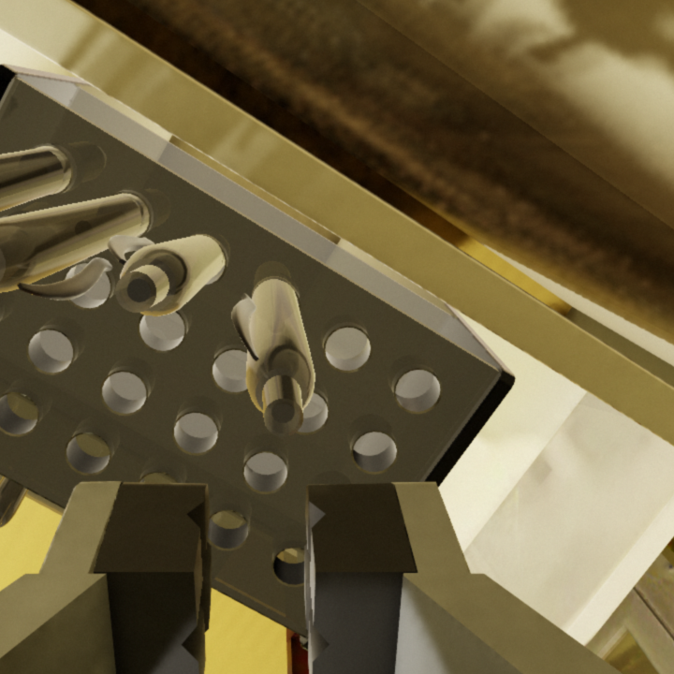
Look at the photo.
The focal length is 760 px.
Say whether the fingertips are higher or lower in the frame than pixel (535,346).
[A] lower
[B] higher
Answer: A
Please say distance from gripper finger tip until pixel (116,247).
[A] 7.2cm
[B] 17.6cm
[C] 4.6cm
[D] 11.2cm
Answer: C
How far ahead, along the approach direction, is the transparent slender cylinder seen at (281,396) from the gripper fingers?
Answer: 0.9cm.
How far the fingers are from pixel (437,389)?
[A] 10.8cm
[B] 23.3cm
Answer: A
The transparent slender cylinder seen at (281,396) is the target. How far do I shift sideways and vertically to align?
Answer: Right 0.3cm, up 1.2cm.
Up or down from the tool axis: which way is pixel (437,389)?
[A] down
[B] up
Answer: A
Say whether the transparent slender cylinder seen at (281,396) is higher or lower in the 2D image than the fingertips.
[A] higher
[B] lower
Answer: A
